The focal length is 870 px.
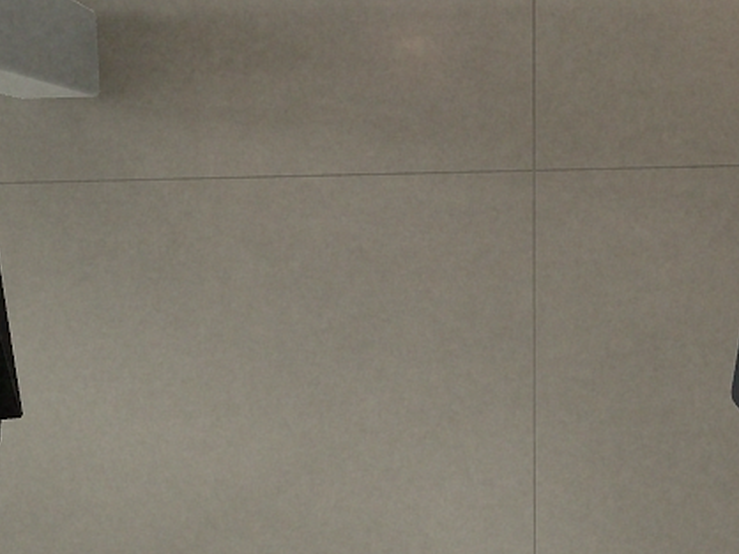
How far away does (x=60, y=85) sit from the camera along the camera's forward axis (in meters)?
0.64

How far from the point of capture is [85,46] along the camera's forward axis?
68.6cm

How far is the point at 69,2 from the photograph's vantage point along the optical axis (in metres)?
0.66

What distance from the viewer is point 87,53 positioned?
690 millimetres

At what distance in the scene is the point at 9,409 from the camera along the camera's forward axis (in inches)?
3.32

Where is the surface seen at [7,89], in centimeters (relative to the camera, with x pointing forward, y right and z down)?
(65.3, -27.2, -14.1)

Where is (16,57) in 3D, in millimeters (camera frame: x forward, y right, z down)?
(562, -228, -142)

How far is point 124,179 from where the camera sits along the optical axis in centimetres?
72.7

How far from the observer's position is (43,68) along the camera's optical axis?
1.981 feet

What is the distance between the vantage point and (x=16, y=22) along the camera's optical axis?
0.56 m

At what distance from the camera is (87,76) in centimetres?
68.9
